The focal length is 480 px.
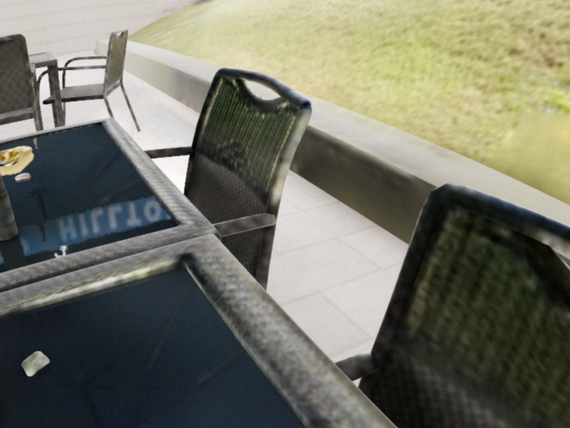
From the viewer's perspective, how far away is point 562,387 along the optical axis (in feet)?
1.260

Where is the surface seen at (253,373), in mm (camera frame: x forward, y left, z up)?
(430, 30, -150)

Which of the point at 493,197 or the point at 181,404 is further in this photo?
the point at 493,197

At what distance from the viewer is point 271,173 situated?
0.912m

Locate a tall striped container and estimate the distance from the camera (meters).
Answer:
(7, 228), 0.645 meters

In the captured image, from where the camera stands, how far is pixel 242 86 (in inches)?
43.96

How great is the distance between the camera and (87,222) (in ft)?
2.310

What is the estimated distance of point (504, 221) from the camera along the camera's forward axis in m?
0.447

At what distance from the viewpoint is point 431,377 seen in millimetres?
497

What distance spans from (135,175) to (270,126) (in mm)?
290

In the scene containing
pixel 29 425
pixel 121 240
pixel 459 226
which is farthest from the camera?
pixel 121 240

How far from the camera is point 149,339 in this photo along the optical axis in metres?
0.469

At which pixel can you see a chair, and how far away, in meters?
[257, 166], 0.978 meters

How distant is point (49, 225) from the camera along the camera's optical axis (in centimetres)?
69.6

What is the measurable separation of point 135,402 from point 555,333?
0.403m

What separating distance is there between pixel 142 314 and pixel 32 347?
130mm

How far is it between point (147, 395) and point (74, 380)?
0.257ft

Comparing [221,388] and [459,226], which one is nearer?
[221,388]

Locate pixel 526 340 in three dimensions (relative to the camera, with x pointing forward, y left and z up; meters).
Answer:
(0.424, -0.243, -0.125)
